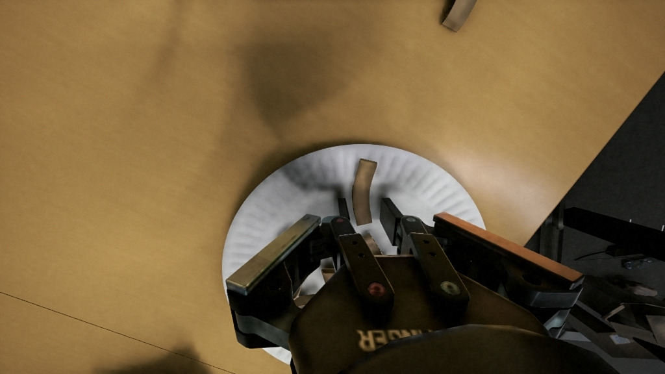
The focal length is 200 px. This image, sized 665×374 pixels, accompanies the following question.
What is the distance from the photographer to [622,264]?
1069 mm

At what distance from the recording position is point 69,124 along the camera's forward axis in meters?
0.154

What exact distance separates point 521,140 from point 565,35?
0.253 ft

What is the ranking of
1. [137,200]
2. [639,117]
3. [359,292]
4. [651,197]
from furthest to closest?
1. [651,197]
2. [639,117]
3. [137,200]
4. [359,292]

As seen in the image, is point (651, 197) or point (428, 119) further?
point (651, 197)

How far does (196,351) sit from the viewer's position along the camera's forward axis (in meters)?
0.207

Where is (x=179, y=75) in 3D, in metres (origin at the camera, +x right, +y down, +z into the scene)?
(-0.113, -0.082, 0.148)

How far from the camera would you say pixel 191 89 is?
0.150 metres

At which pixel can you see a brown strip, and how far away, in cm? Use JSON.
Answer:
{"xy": [361, 189], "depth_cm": 15.8}

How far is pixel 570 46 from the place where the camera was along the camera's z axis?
149 mm

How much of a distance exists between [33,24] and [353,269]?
10.47 inches

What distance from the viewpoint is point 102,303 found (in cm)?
19.1

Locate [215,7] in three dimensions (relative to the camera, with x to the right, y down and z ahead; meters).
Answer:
(-0.081, -0.124, 0.139)

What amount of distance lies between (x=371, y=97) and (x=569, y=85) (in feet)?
0.505

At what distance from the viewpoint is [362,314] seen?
2.60 inches

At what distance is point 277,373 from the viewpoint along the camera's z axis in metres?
0.216

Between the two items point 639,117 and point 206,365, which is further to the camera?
point 639,117

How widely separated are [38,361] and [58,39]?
12.18 inches
